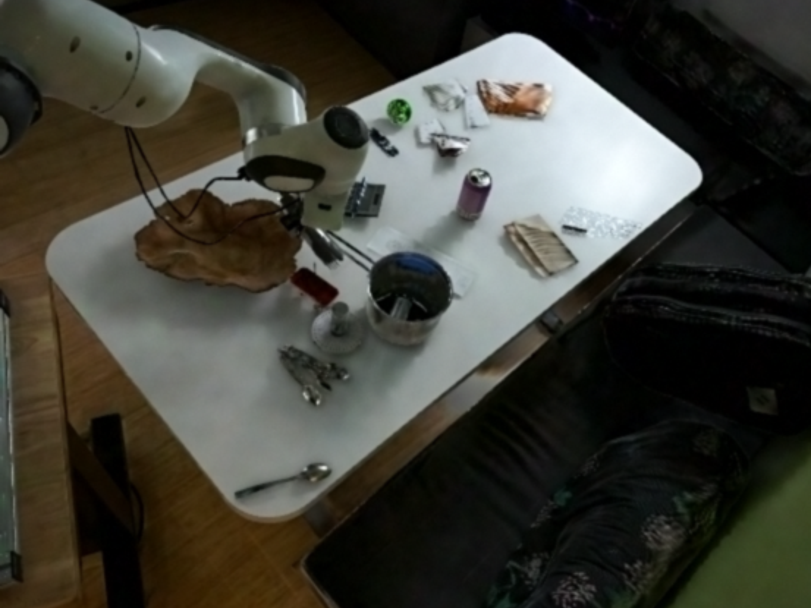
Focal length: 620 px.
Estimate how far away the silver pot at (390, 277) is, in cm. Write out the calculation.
True size ~ 15.6 cm
Edges: (373, 328), (392, 253)
Size in the image = sqrt((392 - 373)**2 + (328 - 253)**2) = 77 px
Distance from the camera = focal length * true size / size in the image = 620 * 15.6 / 77 = 125.6 cm
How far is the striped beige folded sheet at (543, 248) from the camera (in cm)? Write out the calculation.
True size ~ 16.4 cm
Edges: (520, 219), (560, 270)
Size in the image = sqrt((560 - 520)**2 + (270 - 219)**2) = 65 px
Distance from the camera = focal length * true size / size in the image = 620 * 16.4 / 65 = 156.4 cm
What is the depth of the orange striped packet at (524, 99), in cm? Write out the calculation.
True size ~ 21.1 cm
Edges: (481, 96), (551, 101)
Size in the image = sqrt((551 - 481)**2 + (101 - 96)**2) = 70 px
Distance from the camera = focal length * true size / size in the image = 620 * 21.1 / 70 = 186.9 cm
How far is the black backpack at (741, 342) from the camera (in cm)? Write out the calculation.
True size ~ 34.7 cm
Edges: (717, 416), (765, 272)
Size in the image = sqrt((765 - 717)**2 + (416 - 272)**2) = 152 px
Distance from the camera = focal length * true size / size in the image = 620 * 34.7 / 152 = 141.5 cm
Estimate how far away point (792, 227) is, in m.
2.11
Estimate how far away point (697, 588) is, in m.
1.12
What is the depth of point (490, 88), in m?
1.77
